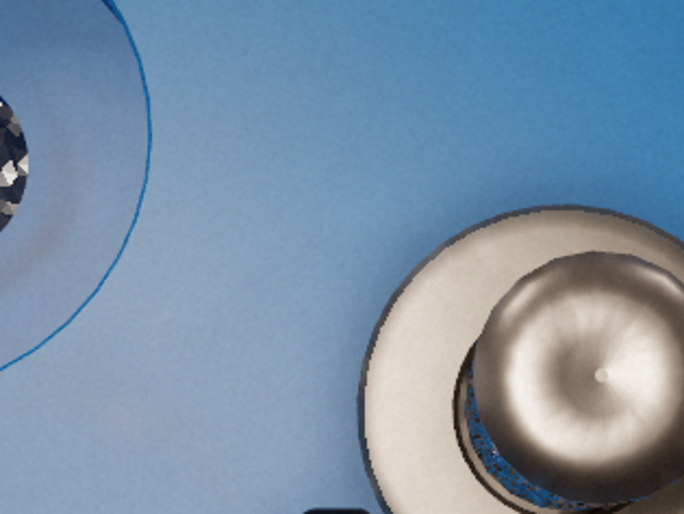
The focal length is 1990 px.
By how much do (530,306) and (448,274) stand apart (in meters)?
0.035

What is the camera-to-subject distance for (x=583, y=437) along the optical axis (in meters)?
0.122

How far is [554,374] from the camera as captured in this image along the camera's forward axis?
0.123 meters

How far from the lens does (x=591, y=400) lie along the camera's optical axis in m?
0.122

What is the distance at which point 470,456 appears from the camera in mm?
159

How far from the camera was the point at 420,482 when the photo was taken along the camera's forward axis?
0.156 m

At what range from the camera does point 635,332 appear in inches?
4.83

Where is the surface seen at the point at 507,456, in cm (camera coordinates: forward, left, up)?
(12.3, -1.0, -1.2)

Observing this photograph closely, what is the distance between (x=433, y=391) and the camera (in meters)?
0.157

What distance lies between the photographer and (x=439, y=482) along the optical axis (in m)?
0.156

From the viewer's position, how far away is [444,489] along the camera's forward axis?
0.511ft

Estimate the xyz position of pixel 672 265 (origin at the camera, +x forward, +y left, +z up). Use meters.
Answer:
(0.157, -0.026, -0.001)

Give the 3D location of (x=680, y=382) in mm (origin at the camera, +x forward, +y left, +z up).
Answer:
(122, -21, -8)
